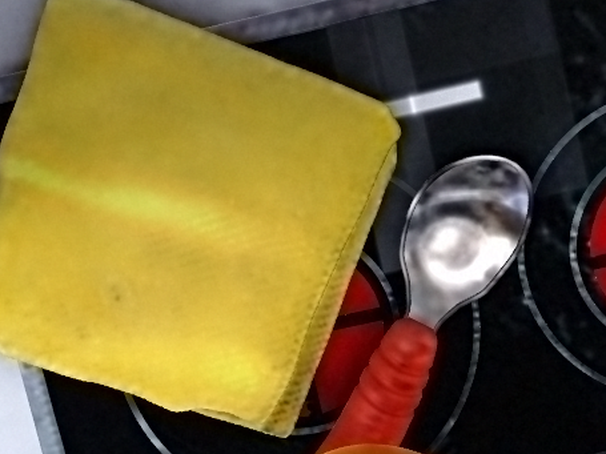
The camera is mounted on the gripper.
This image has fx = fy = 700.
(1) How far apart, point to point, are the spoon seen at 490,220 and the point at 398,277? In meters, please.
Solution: 0.031 m
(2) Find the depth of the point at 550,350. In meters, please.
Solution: It's 0.202 m away.
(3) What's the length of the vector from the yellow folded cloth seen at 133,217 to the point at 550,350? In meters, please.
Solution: roughly 0.125 m
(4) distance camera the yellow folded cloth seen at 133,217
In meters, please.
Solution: The camera is 0.204 m from the yellow folded cloth seen at 133,217.
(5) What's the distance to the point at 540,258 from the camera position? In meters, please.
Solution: About 0.198 m from the camera.
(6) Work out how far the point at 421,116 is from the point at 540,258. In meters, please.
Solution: 0.053 m
